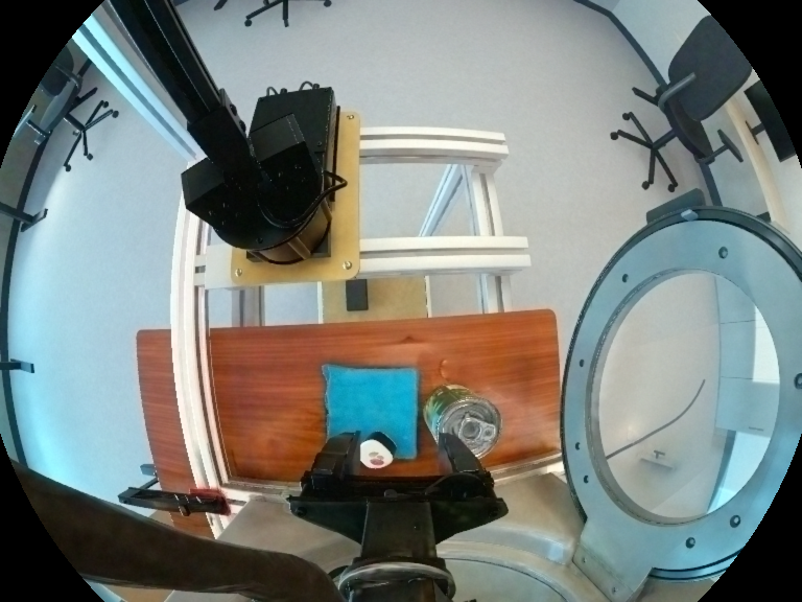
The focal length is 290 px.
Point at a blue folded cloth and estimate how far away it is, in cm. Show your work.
Position in the image: (388, 394)
Endpoints: (327, 410), (417, 413)
Size in pixels = sqrt((417 - 327)**2 + (413 - 410)**2) = 90 px
Actual size ~ 10.3 cm
Distance = focal length * actual size / size in pixels = 290 * 10.3 / 90 = 33.2 cm
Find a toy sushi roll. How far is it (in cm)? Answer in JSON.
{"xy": [372, 449], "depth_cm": 28.1}
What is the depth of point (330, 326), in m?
0.330
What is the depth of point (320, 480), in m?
0.119
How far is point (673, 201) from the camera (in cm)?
13.8
